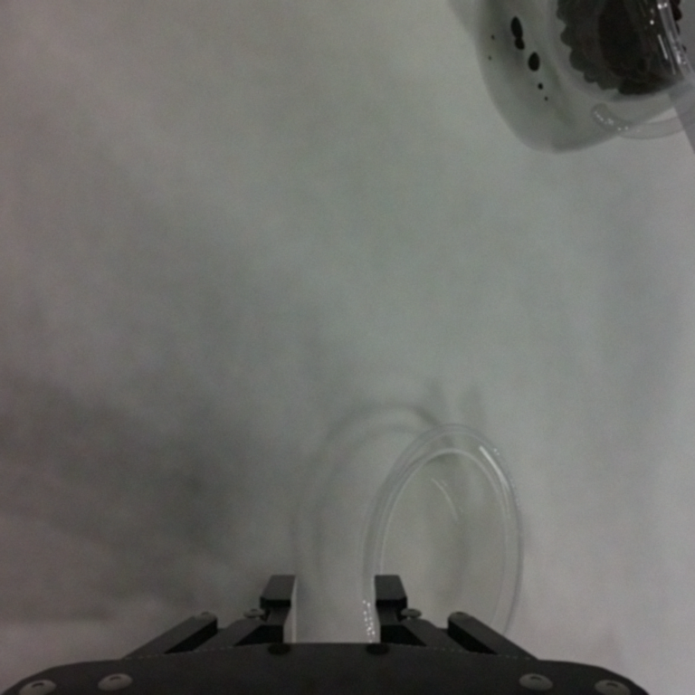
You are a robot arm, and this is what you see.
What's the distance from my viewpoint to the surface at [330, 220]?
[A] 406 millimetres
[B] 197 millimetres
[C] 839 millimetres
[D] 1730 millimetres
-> [B]
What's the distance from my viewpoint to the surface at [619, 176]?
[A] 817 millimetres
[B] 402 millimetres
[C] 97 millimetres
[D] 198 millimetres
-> [B]
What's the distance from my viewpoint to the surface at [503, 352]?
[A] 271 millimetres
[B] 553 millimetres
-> [A]
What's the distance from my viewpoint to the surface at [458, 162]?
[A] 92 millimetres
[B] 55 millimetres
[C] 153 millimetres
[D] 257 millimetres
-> [D]
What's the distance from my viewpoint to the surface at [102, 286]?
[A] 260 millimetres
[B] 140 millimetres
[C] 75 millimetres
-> [B]
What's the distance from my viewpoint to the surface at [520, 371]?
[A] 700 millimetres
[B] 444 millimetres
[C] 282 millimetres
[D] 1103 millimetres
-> [C]
